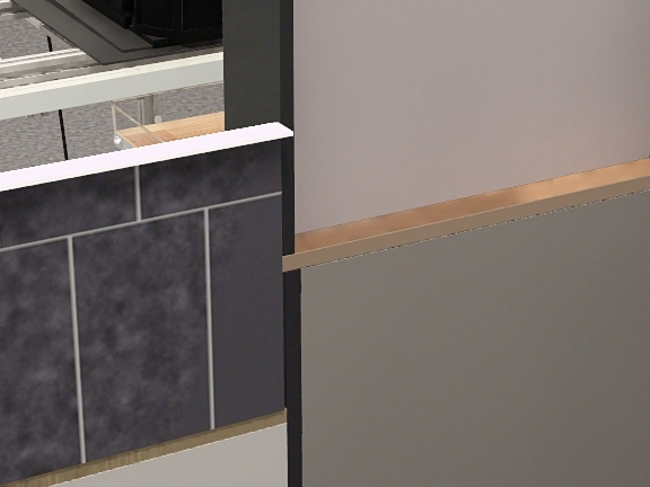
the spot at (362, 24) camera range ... 1.3 metres.
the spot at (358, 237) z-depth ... 1.3 metres.
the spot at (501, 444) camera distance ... 1.4 metres.
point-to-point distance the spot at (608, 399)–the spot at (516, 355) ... 0.1 metres.
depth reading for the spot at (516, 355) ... 1.4 metres.
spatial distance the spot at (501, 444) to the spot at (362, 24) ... 0.4 metres.
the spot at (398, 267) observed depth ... 1.3 metres.
